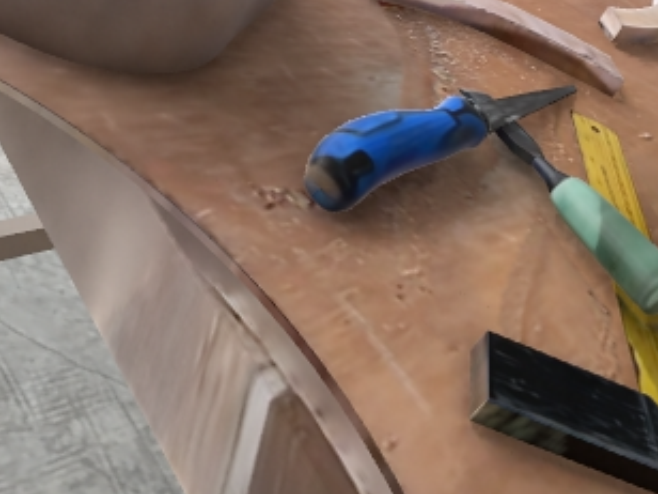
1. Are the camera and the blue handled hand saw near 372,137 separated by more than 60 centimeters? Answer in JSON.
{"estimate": false}
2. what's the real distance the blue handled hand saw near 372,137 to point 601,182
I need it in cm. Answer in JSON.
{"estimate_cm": 18.9}
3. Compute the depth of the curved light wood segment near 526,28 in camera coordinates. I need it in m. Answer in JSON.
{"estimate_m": 0.582}
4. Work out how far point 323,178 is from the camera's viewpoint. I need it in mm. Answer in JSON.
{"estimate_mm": 353}
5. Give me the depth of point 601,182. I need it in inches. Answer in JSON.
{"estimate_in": 19.3}
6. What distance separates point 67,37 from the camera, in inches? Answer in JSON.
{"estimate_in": 13.8}
